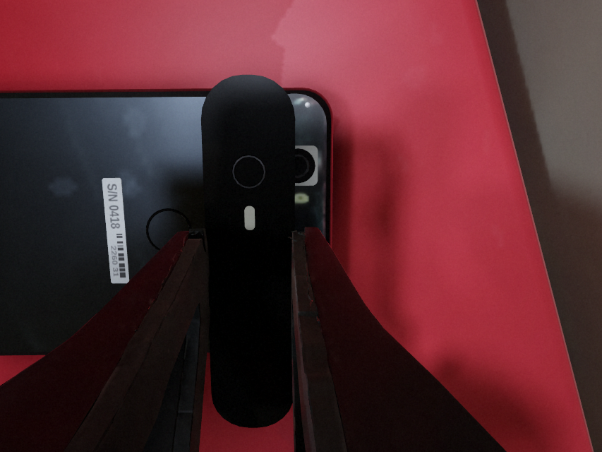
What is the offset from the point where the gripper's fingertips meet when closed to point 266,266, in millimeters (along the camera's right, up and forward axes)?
(3, -3, 2)

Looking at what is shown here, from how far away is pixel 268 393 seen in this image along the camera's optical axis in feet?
0.338

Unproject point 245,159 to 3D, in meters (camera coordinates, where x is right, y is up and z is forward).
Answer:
(-0.010, 0.013, 0.092)

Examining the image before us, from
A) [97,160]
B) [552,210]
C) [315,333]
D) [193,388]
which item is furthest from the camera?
[552,210]

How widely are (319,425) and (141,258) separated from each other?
10.4cm

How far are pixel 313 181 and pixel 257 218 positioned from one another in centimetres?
4.2

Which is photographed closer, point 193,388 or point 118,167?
point 193,388

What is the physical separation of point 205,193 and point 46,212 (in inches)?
2.56

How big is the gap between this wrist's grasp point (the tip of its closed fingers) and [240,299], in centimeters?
1.0

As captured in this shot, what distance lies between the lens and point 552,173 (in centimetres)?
16.1

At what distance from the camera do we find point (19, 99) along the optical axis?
0.126 m

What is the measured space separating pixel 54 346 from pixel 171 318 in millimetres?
97

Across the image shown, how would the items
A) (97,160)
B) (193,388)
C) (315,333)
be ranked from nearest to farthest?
(315,333) → (193,388) → (97,160)

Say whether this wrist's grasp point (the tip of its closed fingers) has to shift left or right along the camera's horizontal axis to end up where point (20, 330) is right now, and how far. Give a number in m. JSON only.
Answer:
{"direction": "left", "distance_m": 0.072}

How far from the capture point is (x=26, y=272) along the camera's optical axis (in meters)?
0.135

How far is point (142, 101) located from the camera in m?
0.127

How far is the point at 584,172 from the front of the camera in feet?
0.471

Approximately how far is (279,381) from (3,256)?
0.289 feet

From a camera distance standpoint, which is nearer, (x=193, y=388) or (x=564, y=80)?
(x=193, y=388)

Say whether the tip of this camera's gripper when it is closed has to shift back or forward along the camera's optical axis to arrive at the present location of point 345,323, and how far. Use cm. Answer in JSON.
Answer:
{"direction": "back", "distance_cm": 3.6}

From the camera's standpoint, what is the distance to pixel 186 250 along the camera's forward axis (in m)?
0.082

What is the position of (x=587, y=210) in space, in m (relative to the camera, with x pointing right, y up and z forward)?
(0.086, 0.005, 0.149)

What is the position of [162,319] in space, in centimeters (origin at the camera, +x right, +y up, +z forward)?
(-1.7, -1.2, 6.0)

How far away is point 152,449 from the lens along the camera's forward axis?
7.7 centimetres

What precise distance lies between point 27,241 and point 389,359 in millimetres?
118

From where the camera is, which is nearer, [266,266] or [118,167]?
[266,266]

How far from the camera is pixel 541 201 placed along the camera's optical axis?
17.5 centimetres
